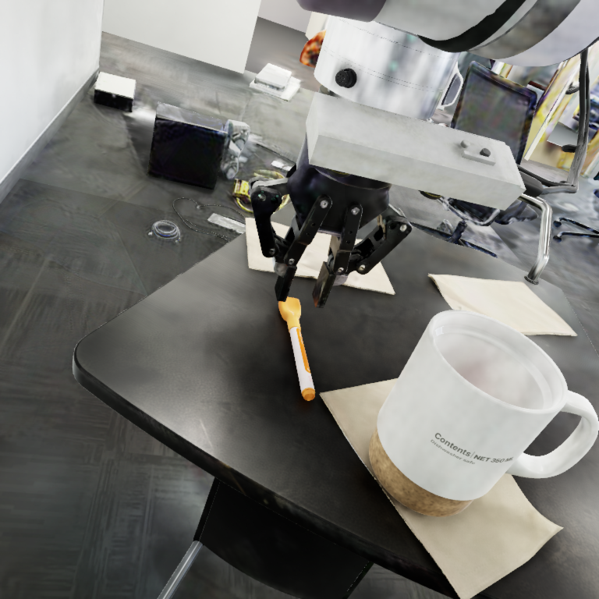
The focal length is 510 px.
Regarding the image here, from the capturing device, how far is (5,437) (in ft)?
4.407

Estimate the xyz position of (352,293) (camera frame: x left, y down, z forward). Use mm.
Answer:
(-56, -6, 539)

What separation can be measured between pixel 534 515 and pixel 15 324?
170.1 cm

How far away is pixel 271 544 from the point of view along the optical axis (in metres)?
1.029

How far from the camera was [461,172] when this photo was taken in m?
0.291

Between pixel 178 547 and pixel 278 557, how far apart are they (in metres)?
0.345

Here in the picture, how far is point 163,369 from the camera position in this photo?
0.374 metres

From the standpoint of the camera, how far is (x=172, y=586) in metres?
1.066

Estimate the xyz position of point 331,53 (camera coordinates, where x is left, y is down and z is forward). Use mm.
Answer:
(-21, -156, 324)

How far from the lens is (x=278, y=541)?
1.017 metres

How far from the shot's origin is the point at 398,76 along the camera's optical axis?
31.1 centimetres

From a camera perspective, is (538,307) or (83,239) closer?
(538,307)

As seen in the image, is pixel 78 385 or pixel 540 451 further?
pixel 78 385

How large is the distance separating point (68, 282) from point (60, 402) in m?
0.578

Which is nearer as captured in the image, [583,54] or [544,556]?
[544,556]

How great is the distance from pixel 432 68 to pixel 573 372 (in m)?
0.385

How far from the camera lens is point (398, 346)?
0.487m
